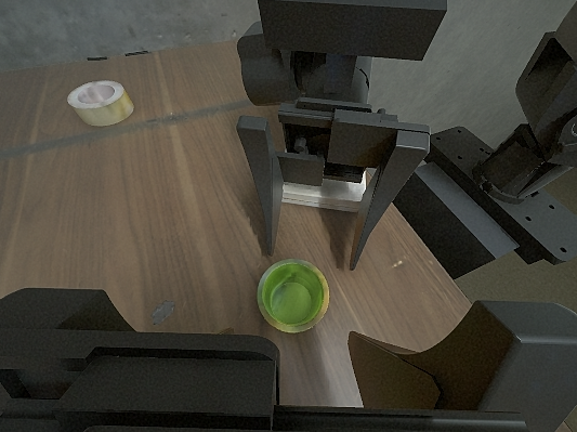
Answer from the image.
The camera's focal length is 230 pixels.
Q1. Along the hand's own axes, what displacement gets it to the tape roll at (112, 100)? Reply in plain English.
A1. For the jaws to reach the tape roll at (112, 100), they need to travel 252 mm to the left, 150 mm up and 246 mm forward.

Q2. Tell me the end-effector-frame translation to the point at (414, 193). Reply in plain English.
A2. Relative to the jaws and in their own frame, the point at (414, 193) is 165 mm to the right, 30 mm up and 207 mm forward.

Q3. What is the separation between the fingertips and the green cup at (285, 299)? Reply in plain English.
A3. The straight-line distance between the gripper tips and the green cup at (285, 299) is 62 mm.

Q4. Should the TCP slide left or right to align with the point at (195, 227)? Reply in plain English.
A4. Aligning the TCP with the point at (195, 227) requires a shift to the left.

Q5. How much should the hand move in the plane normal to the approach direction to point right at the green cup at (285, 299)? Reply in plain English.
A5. The in-plane displacement from the gripper axis to the green cup at (285, 299) amounts to 7 mm to the left and 23 mm down.

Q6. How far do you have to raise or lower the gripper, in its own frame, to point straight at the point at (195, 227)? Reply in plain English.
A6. In the gripper's own frame, the point at (195, 227)'s up/down displacement from the approach line is 19 mm up.

